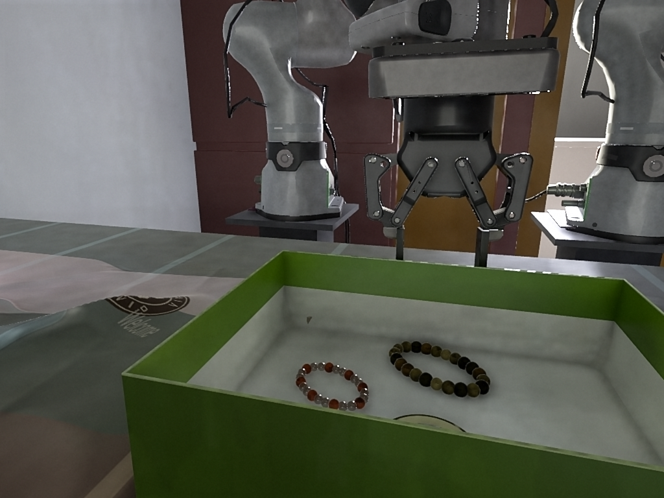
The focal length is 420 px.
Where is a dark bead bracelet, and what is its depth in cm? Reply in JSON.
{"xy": [394, 356], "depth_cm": 33.0}
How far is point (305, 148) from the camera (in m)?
0.80
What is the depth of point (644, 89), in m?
0.63
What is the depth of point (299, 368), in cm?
32.6
